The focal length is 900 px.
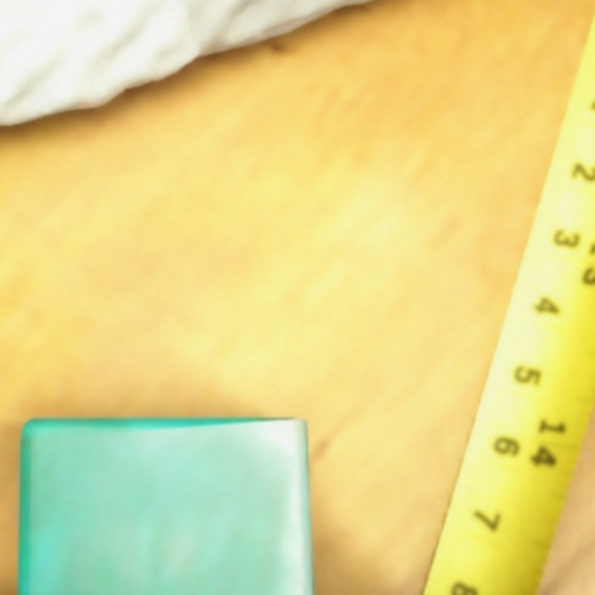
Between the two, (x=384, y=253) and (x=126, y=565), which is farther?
(x=384, y=253)

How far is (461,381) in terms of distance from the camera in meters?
0.123

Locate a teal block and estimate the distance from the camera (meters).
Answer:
[157,583], 0.080 meters

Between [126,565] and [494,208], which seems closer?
[126,565]

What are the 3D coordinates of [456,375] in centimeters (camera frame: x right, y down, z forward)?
(2.2, 1.1, 12.3)

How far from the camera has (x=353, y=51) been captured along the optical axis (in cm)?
13.1

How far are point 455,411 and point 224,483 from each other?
0.049m

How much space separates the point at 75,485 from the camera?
0.081 metres

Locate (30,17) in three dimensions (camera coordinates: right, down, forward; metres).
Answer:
(-0.033, -0.034, 0.112)

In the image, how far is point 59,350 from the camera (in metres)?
0.121

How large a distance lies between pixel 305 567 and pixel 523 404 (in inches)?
1.98

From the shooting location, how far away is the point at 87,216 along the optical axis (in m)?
0.124

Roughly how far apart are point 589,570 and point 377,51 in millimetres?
77

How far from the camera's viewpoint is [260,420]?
84mm

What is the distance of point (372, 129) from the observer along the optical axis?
0.129m

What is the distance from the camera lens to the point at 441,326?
0.125m
